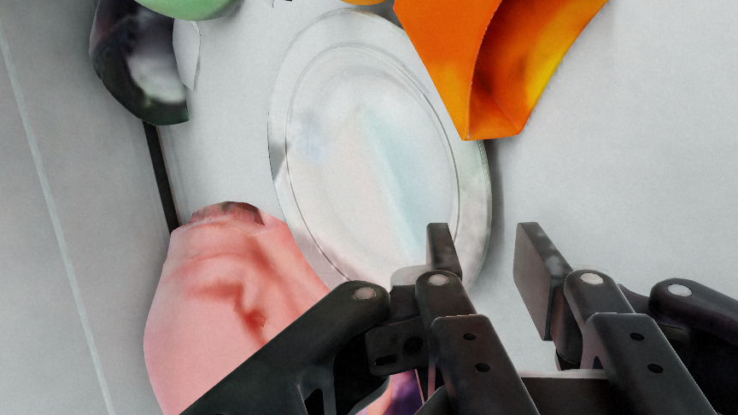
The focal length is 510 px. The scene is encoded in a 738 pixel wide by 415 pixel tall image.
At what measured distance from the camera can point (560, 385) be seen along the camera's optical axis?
91 millimetres

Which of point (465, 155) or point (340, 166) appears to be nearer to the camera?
point (465, 155)

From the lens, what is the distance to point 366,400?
0.12 metres

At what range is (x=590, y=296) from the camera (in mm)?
113

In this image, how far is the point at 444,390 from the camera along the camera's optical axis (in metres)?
0.09

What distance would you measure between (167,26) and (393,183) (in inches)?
9.75

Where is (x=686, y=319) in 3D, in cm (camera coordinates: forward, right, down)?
(10.9, 7.0, 2.5)

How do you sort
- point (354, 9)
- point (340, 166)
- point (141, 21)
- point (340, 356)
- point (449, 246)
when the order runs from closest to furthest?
1. point (340, 356)
2. point (449, 246)
3. point (354, 9)
4. point (340, 166)
5. point (141, 21)

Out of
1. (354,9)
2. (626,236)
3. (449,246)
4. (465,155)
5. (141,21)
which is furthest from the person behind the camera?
(141,21)

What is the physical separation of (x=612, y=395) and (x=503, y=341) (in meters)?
0.15

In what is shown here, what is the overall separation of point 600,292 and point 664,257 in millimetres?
71

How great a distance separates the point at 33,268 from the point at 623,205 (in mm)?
438

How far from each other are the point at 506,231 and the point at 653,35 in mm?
92

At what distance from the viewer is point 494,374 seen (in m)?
0.08

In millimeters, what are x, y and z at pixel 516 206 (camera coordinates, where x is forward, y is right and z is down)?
(207, 61, 0)

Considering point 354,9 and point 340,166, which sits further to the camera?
point 340,166

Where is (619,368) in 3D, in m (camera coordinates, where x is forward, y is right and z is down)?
(0.086, 0.043, 0.028)

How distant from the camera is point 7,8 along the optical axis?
0.38m

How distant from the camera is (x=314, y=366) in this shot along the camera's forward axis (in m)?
0.10

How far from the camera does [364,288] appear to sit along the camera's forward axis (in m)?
0.12

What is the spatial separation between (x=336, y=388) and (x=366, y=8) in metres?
0.18

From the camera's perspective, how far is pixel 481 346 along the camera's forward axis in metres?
0.09

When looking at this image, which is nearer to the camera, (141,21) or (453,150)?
(453,150)
